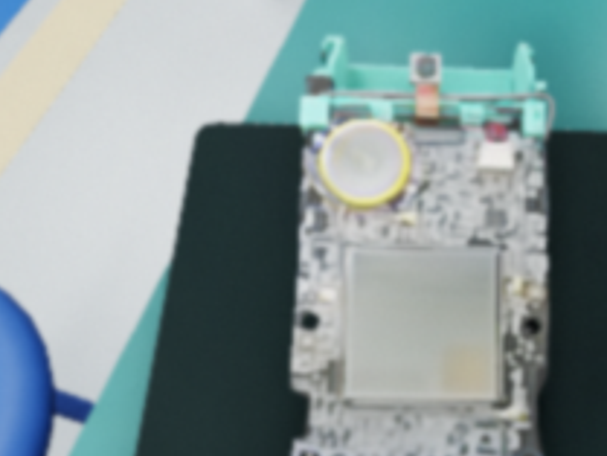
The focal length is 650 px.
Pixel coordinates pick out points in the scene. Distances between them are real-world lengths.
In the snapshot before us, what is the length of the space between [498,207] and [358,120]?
4.5 cm

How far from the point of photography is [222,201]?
0.233m

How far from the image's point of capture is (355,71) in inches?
9.36

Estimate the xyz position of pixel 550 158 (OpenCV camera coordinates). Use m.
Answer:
(0.089, -0.026, 0.225)

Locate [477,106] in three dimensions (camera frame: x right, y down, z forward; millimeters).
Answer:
(50, -35, 181)

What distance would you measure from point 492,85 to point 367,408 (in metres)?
0.125

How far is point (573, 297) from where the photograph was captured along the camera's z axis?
0.638 ft

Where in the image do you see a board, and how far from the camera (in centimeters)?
(419,312), 16.8 centimeters

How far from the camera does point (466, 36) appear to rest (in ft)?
0.918

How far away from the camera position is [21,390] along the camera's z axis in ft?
1.704

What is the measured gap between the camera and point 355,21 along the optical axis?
29.2cm

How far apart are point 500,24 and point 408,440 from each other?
7.73 inches

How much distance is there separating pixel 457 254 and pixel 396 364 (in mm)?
33

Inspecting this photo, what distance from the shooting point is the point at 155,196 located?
115.8 centimetres

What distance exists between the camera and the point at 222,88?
4.180 feet
